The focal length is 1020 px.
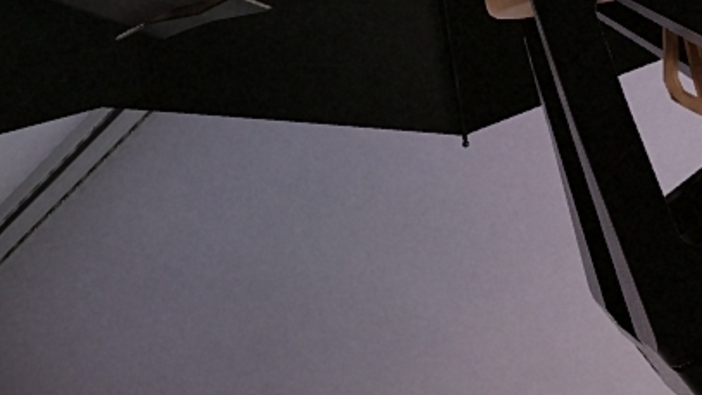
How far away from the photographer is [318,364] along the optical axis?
0.777 m

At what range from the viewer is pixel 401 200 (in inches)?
30.36

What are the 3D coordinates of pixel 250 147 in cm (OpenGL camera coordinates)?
(-7.9, 3.9, -81.0)

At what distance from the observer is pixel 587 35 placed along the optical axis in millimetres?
187

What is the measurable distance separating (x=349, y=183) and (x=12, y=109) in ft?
1.131

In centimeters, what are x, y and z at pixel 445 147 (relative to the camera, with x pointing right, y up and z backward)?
(7.1, 3.7, -76.5)

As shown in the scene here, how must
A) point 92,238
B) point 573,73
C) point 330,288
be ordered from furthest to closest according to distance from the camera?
point 92,238
point 330,288
point 573,73

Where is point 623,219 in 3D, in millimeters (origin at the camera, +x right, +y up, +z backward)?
(48, -4, -180)

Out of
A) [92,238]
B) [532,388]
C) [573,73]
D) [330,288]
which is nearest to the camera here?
[573,73]

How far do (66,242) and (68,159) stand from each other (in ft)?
0.231

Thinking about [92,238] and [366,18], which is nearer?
[366,18]

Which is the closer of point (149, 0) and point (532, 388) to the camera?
point (149, 0)

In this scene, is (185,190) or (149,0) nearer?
(149,0)

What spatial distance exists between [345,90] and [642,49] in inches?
6.07

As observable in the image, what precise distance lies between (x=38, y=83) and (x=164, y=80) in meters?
0.063

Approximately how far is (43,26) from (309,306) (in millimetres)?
365

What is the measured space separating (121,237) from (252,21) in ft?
1.197

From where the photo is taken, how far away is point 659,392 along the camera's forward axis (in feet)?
2.311

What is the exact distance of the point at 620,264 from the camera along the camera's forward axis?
0.614 ft

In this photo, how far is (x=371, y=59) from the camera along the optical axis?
0.547m

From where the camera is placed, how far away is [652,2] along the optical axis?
0.610ft

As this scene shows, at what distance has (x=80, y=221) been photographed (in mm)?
848

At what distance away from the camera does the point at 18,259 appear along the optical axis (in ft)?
2.824
